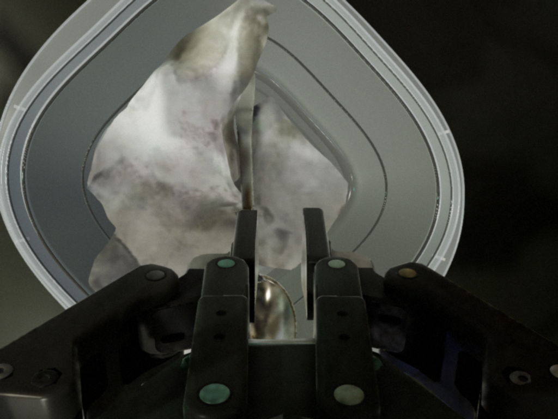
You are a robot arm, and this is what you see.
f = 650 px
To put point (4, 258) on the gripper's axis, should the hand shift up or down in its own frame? down
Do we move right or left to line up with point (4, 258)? left
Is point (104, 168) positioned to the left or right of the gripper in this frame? left
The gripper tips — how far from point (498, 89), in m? 0.175
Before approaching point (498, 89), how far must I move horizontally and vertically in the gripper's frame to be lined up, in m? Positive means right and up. [0.113, 0.018]
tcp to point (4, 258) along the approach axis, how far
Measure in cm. 8.7
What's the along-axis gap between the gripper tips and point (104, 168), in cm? 7.9
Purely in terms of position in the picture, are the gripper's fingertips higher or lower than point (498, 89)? lower
